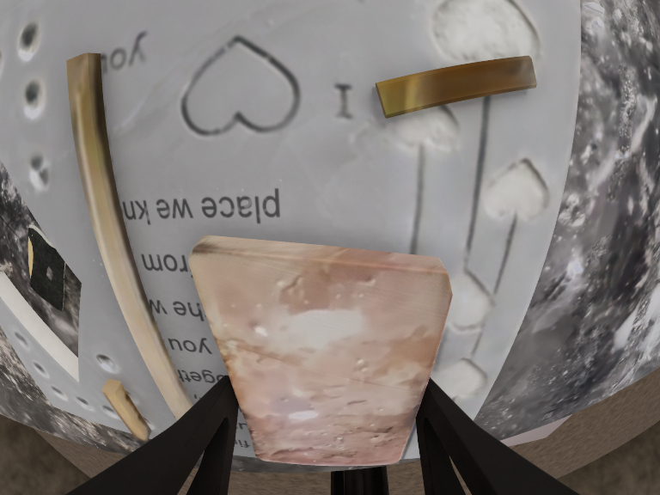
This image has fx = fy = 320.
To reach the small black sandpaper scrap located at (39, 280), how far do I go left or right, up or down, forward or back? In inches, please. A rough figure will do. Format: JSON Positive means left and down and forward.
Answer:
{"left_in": 6, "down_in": -1, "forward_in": 1}
